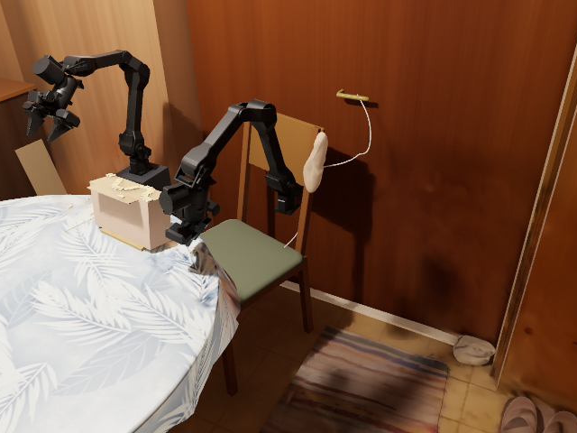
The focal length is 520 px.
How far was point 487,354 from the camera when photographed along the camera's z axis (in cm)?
207.2

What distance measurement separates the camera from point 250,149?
2.078m

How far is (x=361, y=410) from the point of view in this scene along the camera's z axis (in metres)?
1.906

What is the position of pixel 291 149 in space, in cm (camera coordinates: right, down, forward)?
(1.2, -25.0, 192.3)

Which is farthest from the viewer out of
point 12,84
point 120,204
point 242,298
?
point 12,84

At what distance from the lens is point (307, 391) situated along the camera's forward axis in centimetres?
198.9

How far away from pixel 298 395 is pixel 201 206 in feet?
3.196

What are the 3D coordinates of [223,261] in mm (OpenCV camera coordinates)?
(-245, 168, 1947)

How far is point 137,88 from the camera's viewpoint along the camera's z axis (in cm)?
179.8

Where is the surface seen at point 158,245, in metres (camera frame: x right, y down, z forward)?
(-0.377, 0.085, 1.506)

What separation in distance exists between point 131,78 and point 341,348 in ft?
4.382

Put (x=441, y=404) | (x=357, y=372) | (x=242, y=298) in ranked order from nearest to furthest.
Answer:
(x=242, y=298) → (x=441, y=404) → (x=357, y=372)

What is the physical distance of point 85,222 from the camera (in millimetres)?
1639

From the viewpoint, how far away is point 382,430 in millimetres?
1833

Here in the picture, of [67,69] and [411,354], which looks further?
[411,354]

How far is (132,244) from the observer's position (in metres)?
1.517

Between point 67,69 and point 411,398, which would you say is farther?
point 411,398

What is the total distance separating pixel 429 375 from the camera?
2034mm

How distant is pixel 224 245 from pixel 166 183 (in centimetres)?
32.7

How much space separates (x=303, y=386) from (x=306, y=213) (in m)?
0.677

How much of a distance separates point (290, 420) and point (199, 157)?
108.6 centimetres

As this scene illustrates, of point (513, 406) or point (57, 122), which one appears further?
point (513, 406)

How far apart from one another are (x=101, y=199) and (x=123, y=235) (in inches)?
4.99
